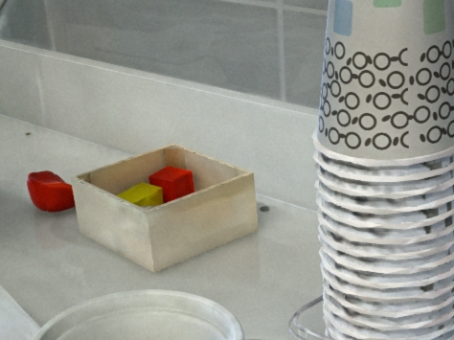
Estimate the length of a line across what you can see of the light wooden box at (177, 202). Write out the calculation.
Actual span ≈ 18.4 cm
Endpoints: (83, 234), (253, 177)
Apparent span = √((253 − 83)² + (234 − 177)²) = 179 px
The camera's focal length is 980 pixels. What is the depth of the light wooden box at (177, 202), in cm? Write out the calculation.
Distance from the camera = focal length × actual span / apparent span = 980 × 18.4 / 179 = 100.7 cm
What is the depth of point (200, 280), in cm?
90.0
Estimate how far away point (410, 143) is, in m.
0.52
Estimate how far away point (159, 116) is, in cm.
115.3
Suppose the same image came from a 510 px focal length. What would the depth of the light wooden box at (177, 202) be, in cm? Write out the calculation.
Distance from the camera = focal length × actual span / apparent span = 510 × 18.4 / 179 = 52.4 cm
